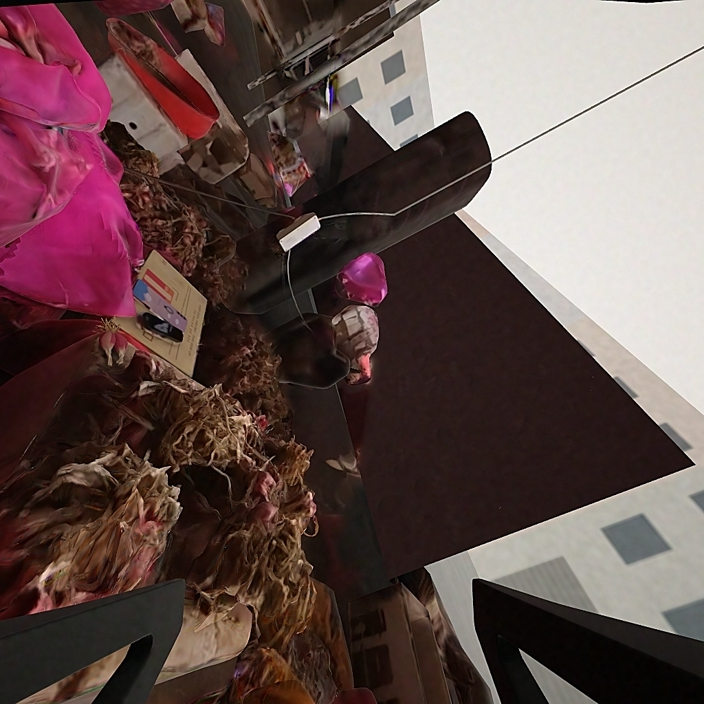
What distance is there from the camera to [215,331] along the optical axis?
101.3 cm

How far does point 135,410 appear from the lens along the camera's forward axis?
1.259 ft

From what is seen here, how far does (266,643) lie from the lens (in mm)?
391

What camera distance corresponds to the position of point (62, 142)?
1.283 feet

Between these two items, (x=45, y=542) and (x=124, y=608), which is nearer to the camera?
(x=124, y=608)

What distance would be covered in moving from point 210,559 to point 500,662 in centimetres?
43.6

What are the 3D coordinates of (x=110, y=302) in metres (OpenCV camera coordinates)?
(-0.548, -0.111, 0.671)

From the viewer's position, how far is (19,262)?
53.0 centimetres

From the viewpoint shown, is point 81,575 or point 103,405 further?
point 103,405

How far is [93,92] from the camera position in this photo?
37.1 cm

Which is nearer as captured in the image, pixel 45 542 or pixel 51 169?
pixel 45 542

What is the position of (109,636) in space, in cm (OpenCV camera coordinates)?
(-5.3, 6.2, 6.4)

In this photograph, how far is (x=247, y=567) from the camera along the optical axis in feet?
1.173

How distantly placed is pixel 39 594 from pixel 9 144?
0.452 meters

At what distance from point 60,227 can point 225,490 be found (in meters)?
0.679

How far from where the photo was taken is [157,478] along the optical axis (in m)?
0.309

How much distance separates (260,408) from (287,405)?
189 millimetres
